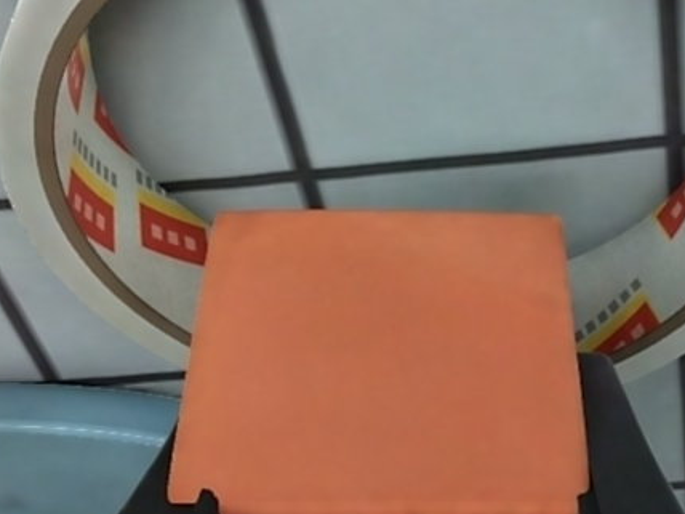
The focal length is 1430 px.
Q: Report the depth value at the orange block @ (418, 383). Give it in m. Roughly is fine.
A: 0.12m or so.
Q: Please report how much more distance separates the camera from pixel (4, 469) than from pixel (109, 87). Give it in m. Roughly is fine.
A: 0.06m.
Q: Please give distance of the orange block @ (418, 383) from pixel (268, 159). Give it in m. Roughly is fine.
A: About 0.06m, straight-line.
Q: Find out if pixel (268, 159) is farther than 0.1m from the camera
Reply YES or NO.
A: YES
Q: Pixel (452, 7) is how far from the camera? Give it in m. Roughly is fine.
A: Roughly 0.16m from the viewpoint.
Q: What distance is pixel (400, 156) from the camera at? Give it in m. Roughly is fine.
A: Estimated at 0.18m.
Q: Determine whether pixel (432, 85) is located at a distance greater than 0.33m from the camera. Reply YES or NO.
A: NO
